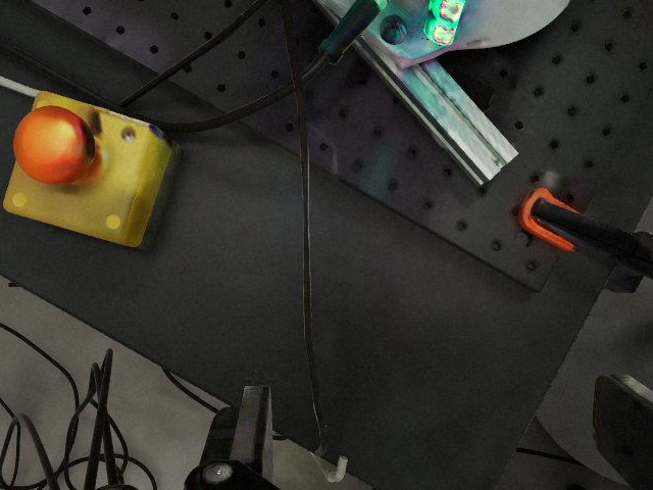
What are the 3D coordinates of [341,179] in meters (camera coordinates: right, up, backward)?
(0.009, 0.042, -0.361)

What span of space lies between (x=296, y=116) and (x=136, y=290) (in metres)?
0.153

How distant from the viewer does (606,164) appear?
370mm

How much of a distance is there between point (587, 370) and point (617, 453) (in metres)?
1.072

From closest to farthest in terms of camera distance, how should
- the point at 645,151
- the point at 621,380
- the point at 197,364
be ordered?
1. the point at 621,380
2. the point at 197,364
3. the point at 645,151

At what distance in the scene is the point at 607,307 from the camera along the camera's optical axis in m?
1.109

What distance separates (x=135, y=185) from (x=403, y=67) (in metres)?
0.172

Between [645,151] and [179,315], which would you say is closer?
[179,315]

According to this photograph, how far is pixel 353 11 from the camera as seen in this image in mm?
299

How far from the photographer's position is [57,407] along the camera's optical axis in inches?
42.18

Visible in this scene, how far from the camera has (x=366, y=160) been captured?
0.361 metres

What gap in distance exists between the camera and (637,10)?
0.379 m

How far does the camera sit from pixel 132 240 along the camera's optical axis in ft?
1.054

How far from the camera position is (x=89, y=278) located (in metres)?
0.358

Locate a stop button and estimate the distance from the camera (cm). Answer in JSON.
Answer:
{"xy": [90, 149], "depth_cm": 28.2}

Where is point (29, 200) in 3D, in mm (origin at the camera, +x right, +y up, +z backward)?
(-167, 25, -308)

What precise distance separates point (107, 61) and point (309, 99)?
13.8cm

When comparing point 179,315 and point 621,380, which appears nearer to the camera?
point 621,380
